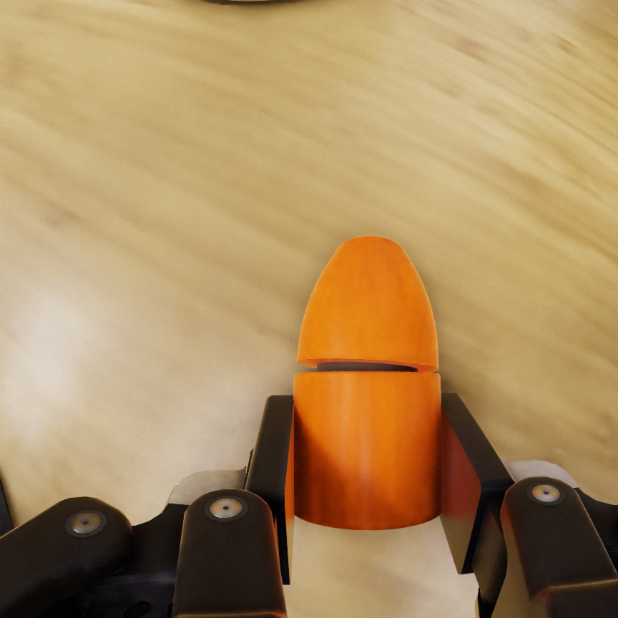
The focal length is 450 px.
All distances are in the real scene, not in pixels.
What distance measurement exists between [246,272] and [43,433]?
8.3cm

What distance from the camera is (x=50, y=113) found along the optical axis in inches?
5.67

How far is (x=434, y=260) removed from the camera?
0.13m

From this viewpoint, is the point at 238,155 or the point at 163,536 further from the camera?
the point at 238,155

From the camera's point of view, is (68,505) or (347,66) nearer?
(68,505)

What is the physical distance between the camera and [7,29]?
157 mm

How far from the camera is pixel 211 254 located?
13.0 cm

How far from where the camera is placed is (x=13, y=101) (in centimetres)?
14.7

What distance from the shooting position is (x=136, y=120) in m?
0.14

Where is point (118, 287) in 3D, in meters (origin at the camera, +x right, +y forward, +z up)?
(-0.058, 0.130, 0.006)

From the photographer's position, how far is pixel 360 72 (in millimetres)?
141

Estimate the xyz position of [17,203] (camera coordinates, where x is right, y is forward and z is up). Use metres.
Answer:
(-0.106, 0.137, 0.037)

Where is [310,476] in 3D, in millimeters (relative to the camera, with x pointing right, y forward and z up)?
(0, 82, -32)

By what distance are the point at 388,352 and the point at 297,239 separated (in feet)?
0.19

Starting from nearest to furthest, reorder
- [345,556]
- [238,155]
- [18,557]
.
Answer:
1. [18,557]
2. [345,556]
3. [238,155]

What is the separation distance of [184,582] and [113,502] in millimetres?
92

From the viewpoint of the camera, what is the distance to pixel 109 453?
4.74 inches

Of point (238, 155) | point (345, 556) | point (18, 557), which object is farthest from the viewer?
point (238, 155)

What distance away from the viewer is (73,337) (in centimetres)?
12.7

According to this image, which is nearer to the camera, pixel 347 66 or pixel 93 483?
pixel 93 483

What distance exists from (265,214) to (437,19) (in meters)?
0.11

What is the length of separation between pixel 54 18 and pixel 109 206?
11.6cm
